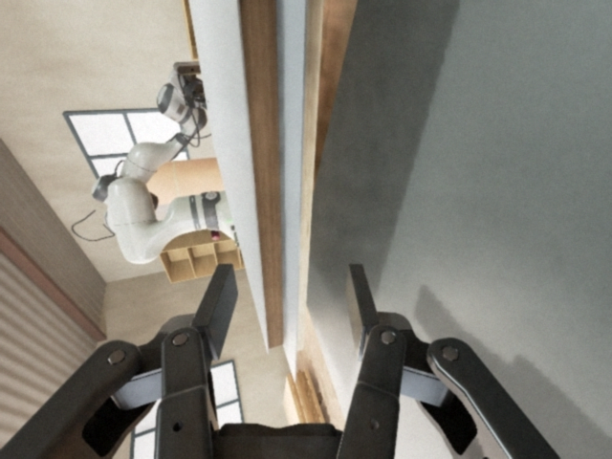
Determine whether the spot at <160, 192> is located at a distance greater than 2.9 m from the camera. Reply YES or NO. NO
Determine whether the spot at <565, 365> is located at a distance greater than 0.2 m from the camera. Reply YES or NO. NO
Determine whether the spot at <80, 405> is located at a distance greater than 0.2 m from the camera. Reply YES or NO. NO
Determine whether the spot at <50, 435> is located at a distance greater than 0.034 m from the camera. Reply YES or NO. YES
